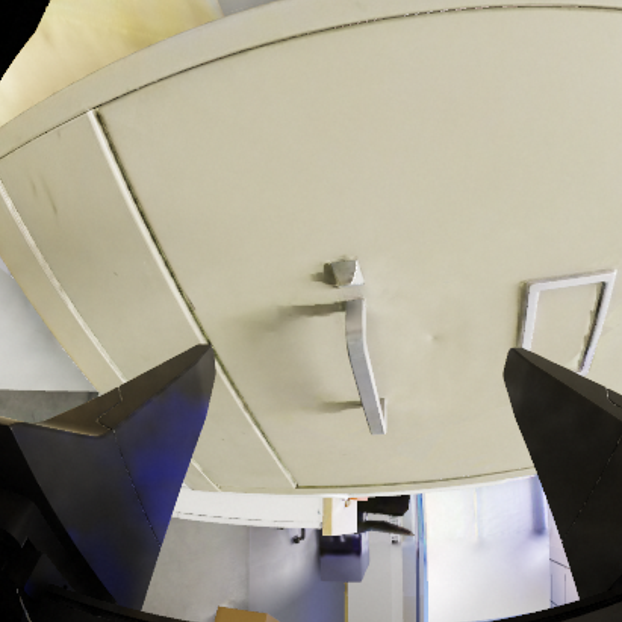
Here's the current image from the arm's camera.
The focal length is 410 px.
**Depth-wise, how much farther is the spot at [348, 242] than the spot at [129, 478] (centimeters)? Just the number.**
12.0

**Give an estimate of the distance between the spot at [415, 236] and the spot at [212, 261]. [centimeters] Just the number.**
10.2

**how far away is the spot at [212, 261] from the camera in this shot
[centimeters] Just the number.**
20.6

